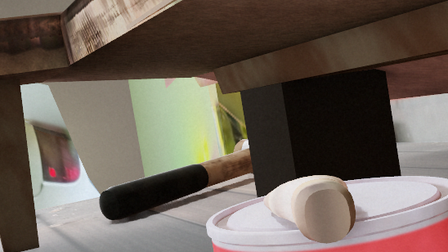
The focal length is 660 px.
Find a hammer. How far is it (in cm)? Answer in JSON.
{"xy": [168, 186], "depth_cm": 69.5}
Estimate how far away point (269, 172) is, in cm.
55.8
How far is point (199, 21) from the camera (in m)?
0.356
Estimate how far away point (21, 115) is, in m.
0.564
